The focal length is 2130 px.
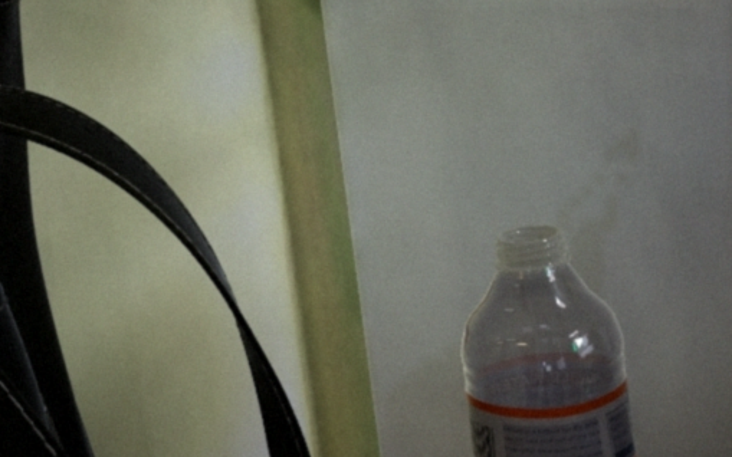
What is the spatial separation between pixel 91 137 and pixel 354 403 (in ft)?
2.521

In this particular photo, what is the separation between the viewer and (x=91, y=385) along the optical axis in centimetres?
124.4

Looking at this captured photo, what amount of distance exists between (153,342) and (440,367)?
20.8 cm

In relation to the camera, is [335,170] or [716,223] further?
[335,170]

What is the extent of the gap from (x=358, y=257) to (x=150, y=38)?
21.7 cm

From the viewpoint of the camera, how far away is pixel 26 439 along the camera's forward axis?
0.589 meters

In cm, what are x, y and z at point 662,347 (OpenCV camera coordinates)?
(18.5, 7.4, 132.9)

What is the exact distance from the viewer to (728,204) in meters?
1.282

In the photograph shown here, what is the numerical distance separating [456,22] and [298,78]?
17.1cm

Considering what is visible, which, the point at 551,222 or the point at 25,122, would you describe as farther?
the point at 551,222

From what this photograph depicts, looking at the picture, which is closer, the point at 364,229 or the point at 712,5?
the point at 712,5

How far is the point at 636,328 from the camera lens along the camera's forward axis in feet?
4.374

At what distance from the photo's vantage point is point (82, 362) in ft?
4.055

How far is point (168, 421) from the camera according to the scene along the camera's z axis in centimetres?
131.8

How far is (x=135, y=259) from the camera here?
4.215 feet

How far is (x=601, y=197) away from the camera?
4.325ft

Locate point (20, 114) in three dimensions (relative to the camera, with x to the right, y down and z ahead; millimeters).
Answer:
(-128, -43, 792)

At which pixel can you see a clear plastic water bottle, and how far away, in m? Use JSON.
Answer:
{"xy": [552, 324], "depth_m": 0.797}
